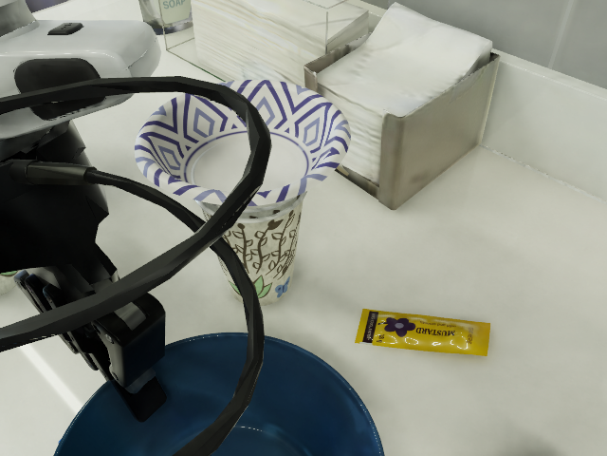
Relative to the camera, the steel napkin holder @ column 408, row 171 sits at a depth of 57.5 centimeters.
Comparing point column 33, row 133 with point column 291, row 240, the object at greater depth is point column 291, row 240.
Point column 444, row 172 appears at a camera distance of 64.1 centimeters.
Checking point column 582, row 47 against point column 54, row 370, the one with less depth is point column 54, row 370.
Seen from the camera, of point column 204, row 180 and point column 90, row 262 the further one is point column 204, row 180.
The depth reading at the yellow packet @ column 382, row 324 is 48.5 centimeters.
